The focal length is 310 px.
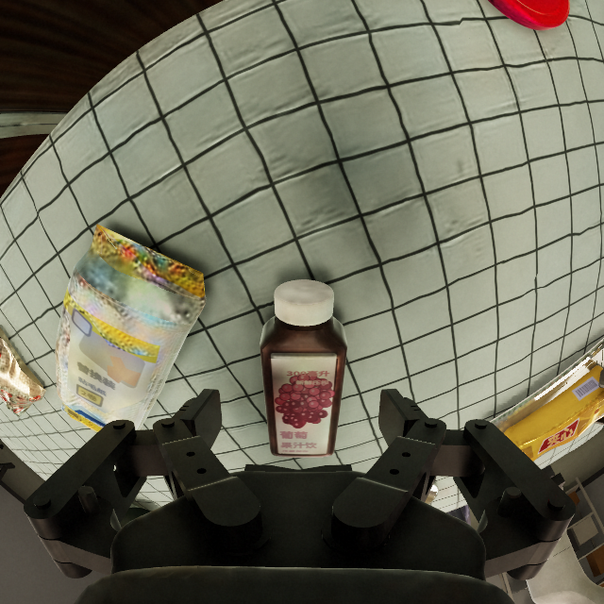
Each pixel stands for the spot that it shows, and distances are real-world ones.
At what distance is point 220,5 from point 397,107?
129 millimetres

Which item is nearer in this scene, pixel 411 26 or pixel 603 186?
pixel 411 26

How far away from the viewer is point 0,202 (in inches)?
6.58

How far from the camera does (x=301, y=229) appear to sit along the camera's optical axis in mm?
190

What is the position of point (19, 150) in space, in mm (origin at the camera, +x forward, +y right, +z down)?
(282, -431, -231)

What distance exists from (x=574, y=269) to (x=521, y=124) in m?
0.143

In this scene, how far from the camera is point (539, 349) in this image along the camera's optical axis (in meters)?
0.239

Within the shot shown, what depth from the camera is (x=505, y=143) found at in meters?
0.157

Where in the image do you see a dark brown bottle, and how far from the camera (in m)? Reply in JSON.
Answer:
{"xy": [306, 420], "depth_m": 0.219}

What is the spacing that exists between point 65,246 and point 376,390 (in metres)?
0.289

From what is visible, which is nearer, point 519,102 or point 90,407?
point 519,102

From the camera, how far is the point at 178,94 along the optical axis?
0.147 meters

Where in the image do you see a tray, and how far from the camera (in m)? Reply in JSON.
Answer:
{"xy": [577, 374], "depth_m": 0.258}

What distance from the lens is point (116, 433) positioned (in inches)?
3.38

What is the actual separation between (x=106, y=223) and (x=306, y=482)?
210mm

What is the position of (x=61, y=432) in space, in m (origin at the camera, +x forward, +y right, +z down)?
(0.309, -0.338, 0.184)

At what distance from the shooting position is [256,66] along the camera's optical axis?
5.55 inches

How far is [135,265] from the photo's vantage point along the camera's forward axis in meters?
0.184

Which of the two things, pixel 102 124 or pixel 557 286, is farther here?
pixel 557 286
